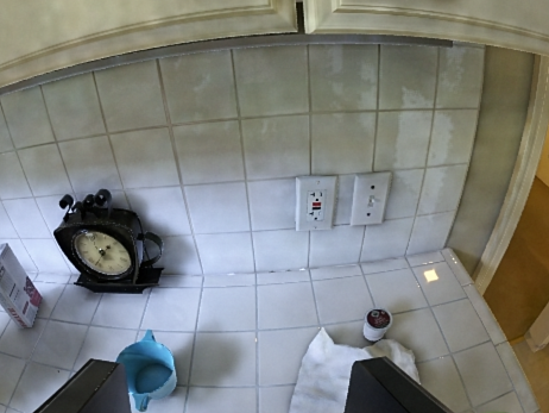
need to line up on the point at (46, 30), how much each way
I need it in cm. Roughly is fine. Answer: Left by 10 cm, up by 14 cm
What distance along the pointing axis separates the jaws from the point at (46, 30) in cm? Roughly is fine. Answer: 7 cm
How far forward, along the gripper's axis, is the point at (515, 1) from the tips of the jaws in cm? Roughly is fine. Answer: 3 cm
